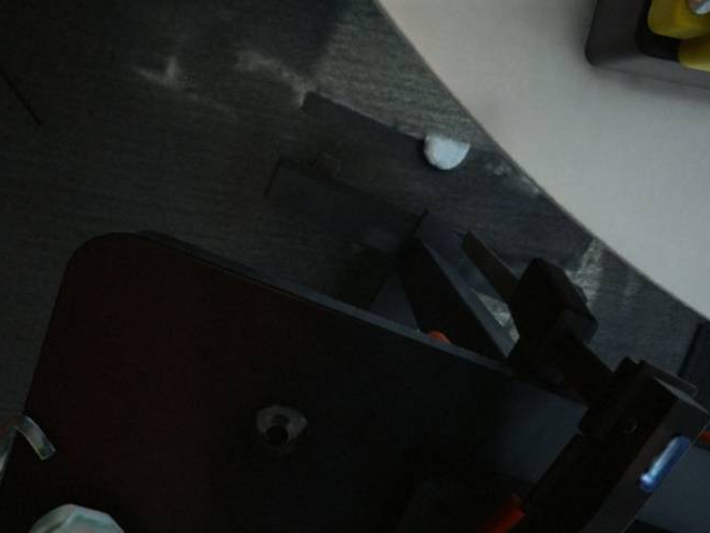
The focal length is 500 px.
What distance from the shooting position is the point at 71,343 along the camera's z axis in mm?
189

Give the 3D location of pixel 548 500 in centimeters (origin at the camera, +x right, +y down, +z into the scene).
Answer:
(7.0, 8.5, 18.0)

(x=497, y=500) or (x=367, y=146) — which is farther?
(x=367, y=146)

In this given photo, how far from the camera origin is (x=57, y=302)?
7.26 inches

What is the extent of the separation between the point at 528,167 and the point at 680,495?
161mm

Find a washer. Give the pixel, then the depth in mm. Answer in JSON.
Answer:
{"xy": [257, 419], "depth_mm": 197}

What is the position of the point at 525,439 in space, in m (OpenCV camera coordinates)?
(0.070, 0.071, 0.204)

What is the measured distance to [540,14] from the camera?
159 millimetres

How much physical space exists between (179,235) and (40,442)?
0.88 metres

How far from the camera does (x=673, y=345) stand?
1.11m

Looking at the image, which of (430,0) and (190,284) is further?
(190,284)

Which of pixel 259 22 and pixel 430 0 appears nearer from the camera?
pixel 430 0

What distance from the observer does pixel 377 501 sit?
8.31 inches

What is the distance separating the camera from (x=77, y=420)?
0.649 feet

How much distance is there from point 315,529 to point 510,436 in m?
0.09

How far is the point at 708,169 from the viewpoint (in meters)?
0.17

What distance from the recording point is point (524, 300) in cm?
25.7

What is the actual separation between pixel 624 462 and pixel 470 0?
152 mm
